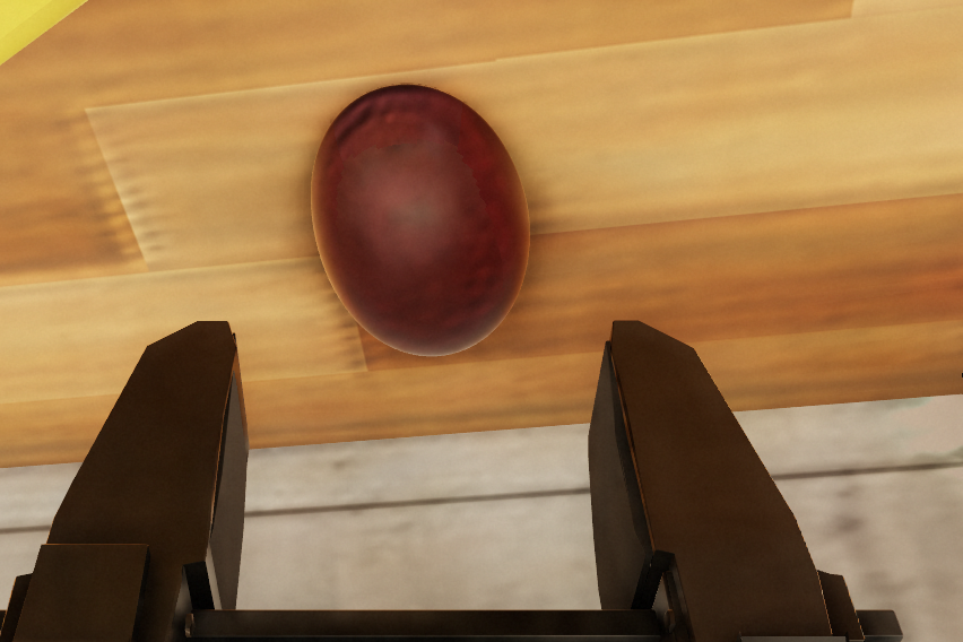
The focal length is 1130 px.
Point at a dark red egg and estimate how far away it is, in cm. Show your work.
Position in the image: (421, 167)
Edge pixels: (317, 245), (524, 193)
Span in pixels = sqrt((524 - 317)**2 + (245 - 193)**2) = 213 px
Real span ~ 3.1 cm
Depth = focal length * real span / span in pixels = 1130 * 3.1 / 213 = 16.4 cm
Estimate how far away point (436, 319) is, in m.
0.165
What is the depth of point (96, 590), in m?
0.111
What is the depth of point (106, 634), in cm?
10.7
